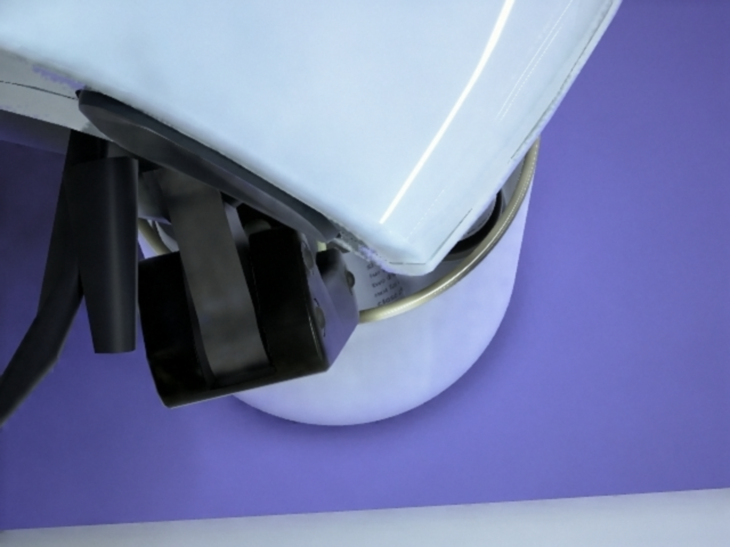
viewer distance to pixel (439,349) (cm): 50.2
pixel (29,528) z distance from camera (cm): 54.4
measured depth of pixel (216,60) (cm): 25.9
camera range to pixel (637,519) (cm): 54.5
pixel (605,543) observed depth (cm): 54.4
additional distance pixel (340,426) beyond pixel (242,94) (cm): 29.0
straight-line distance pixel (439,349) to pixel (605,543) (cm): 7.3
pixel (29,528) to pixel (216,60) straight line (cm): 30.2
